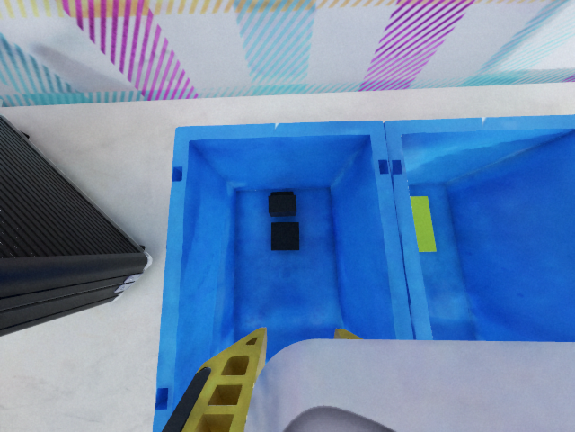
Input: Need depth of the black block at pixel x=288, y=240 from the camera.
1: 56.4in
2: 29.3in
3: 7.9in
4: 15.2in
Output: 3
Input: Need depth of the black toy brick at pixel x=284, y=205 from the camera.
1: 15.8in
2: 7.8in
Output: 2
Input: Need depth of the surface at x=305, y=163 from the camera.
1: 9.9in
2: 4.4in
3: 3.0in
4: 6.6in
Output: 4
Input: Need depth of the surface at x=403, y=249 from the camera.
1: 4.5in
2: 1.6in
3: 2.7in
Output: 1
